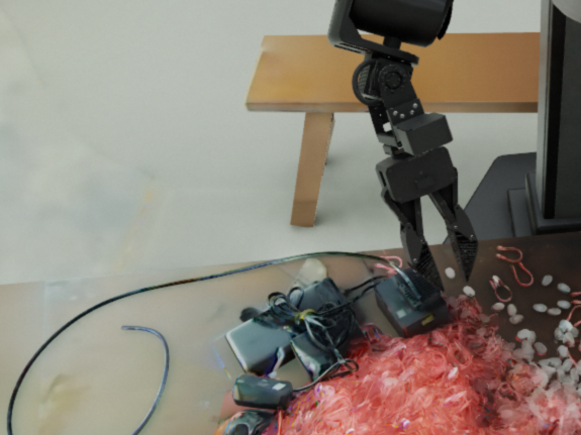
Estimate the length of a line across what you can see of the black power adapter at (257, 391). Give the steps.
True size ~ 7.1 cm
Opposite edges: (233, 388), (291, 397)
Apparent size = sqrt((291 - 233)**2 + (397 - 388)**2) = 59 px
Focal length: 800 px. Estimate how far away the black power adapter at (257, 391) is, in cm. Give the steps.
Depth = focal length * true size / apparent size = 800 * 7.1 / 59 = 96.3 cm
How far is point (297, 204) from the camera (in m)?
2.017
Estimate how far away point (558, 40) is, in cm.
119.5
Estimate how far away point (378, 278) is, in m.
1.090
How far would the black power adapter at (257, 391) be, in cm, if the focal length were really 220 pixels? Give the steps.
Depth = focal length * true size / apparent size = 220 * 7.1 / 59 = 26.5 cm
